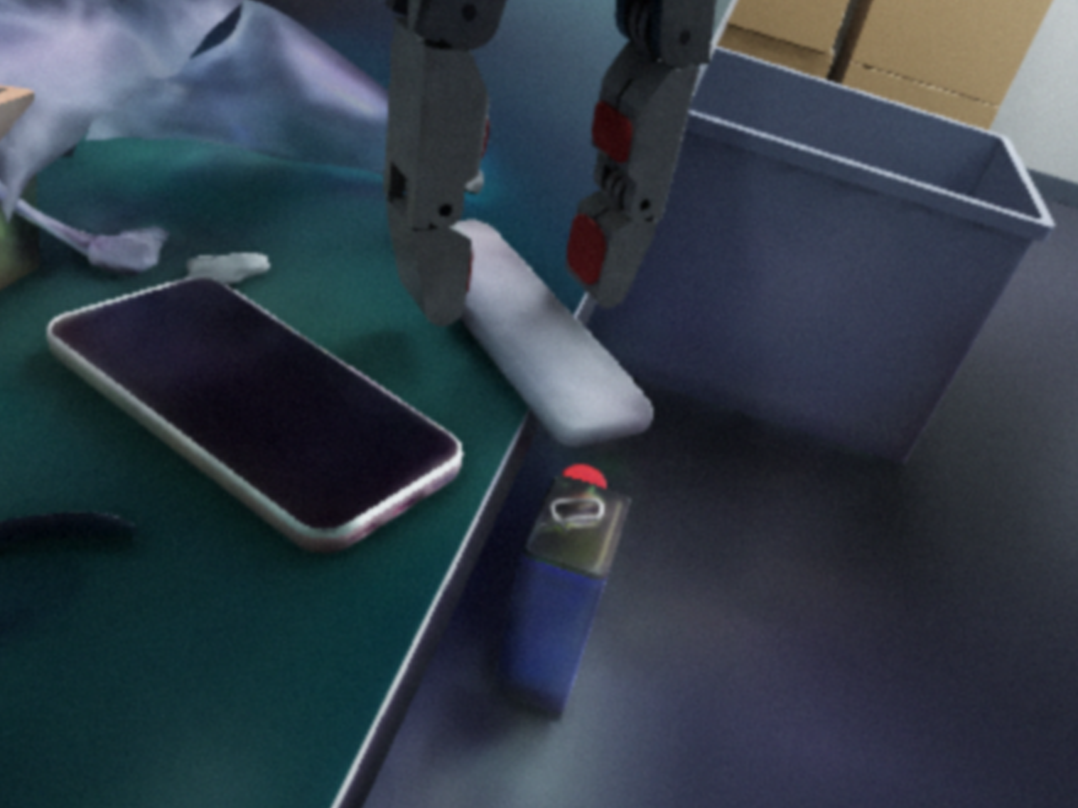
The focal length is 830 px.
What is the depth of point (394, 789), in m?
1.03
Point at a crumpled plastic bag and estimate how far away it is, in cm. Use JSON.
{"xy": [72, 42], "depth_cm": 37.5}
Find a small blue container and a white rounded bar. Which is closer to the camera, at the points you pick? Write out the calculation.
Small blue container: pixel (543, 629), depth ≈ 105.4 cm
White rounded bar: pixel (578, 372), depth ≈ 39.4 cm
Comparison: 39.4 < 105.4
Closer: white rounded bar
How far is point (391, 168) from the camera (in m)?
0.36
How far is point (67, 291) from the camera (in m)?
0.37
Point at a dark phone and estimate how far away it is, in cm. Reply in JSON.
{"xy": [249, 426], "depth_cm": 31.4}
